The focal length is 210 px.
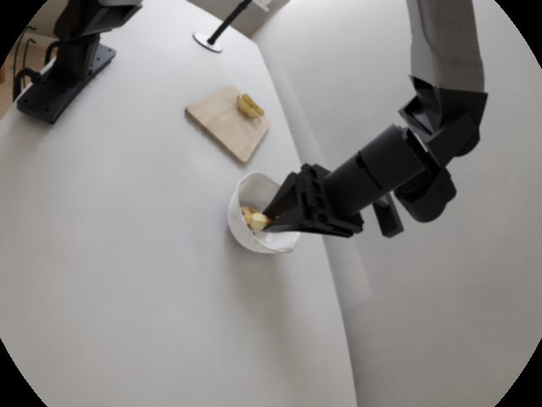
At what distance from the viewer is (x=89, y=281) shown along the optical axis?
5.27 inches

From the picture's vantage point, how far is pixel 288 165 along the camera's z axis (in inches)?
19.97

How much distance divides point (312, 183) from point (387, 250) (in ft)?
0.852

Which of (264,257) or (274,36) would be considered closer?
(264,257)

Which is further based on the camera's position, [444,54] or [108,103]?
[108,103]

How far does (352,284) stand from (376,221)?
0.469 feet

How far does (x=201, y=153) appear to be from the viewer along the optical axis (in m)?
0.315

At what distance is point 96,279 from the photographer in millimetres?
140

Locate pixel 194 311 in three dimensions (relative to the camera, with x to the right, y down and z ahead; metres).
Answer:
(-0.086, 0.121, 0.201)

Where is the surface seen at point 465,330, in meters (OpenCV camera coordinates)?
(0.353, 0.230, 0.207)

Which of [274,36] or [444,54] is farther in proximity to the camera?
[274,36]

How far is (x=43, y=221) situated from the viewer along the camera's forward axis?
11.5cm

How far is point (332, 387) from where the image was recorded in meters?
0.276

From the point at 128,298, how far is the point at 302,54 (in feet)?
2.877

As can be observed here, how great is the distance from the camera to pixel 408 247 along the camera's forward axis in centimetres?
33.5

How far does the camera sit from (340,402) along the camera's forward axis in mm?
267

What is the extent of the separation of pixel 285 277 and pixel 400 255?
0.230 meters
